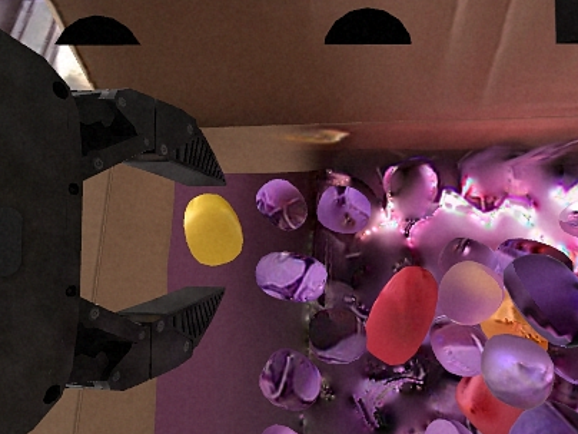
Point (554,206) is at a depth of 8.0 inches.
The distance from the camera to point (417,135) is 6.9 inches.
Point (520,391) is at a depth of 5.0 inches.
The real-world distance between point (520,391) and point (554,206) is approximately 6.1 inches.
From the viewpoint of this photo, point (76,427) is 5.9 inches away.
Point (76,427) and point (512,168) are 13.0 inches apart.
